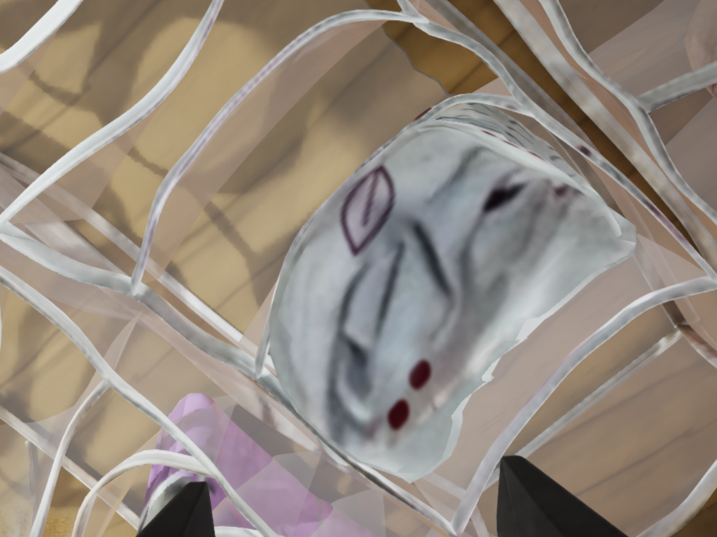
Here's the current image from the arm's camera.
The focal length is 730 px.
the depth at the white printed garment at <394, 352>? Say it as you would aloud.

one hundred forty-one millimetres

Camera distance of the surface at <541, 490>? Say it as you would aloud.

ninety-four millimetres

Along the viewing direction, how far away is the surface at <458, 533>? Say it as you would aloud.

one hundred seventy-eight millimetres

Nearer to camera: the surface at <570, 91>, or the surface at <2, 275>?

the surface at <2, 275>

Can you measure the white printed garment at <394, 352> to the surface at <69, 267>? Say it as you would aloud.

sixty-eight millimetres

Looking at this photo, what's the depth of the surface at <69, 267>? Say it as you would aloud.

one hundred forty-six millimetres

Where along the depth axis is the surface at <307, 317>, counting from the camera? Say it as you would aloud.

one hundred thirty-nine millimetres

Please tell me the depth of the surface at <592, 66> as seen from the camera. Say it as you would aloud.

one hundred thirty-three millimetres

